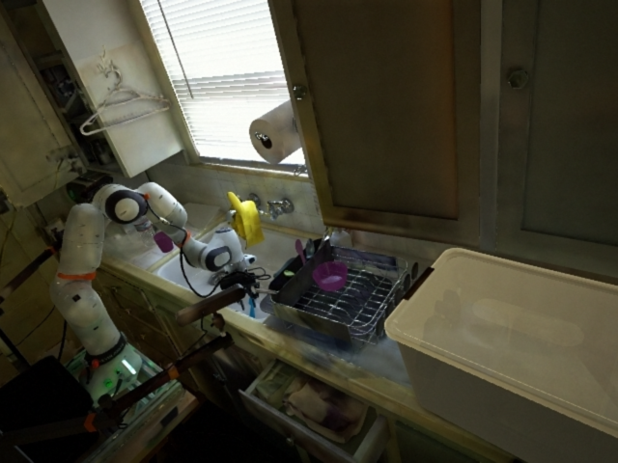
How far is the cabinet door at column 41, row 149 from me, looking through this camera? Use a full sentence.
Answer: The distance between the lens and the cabinet door at column 41, row 149 is 1.93 m.
closest to cam between the dish rack at column 349, row 258 and the open drawer at column 336, row 452? Use a full sentence.
Answer: Looking at the dish rack at column 349, row 258 and the open drawer at column 336, row 452, what sits nearer the lens is the open drawer.
I need to know which of the crumpled cloth at column 343, row 415 and pixel column 182, row 440 is farther from the camera. Use a full sentence.
Answer: Comparing how far the crumpled cloth at column 343, row 415 and pixel column 182, row 440 are from the camera, the farther is pixel column 182, row 440.
For this image, determine the depth of pixel column 415, row 185. Use a full sentence.
Answer: The camera is separated from pixel column 415, row 185 by 0.95 m.
I'd like to know how much farther pixel column 268, row 249 is than pixel column 379, row 138 from where the camera is. Use a full sentence.
Answer: The camera's distance to pixel column 268, row 249 is greater than its distance to pixel column 379, row 138 by 1.06 m.
Between pixel column 603, row 5 and pixel column 314, row 458, which is further from where the shot was taken? Use a full sentence.
Answer: Comparing how far pixel column 314, row 458 and pixel column 603, row 5 are from the camera, the farther is pixel column 314, row 458.
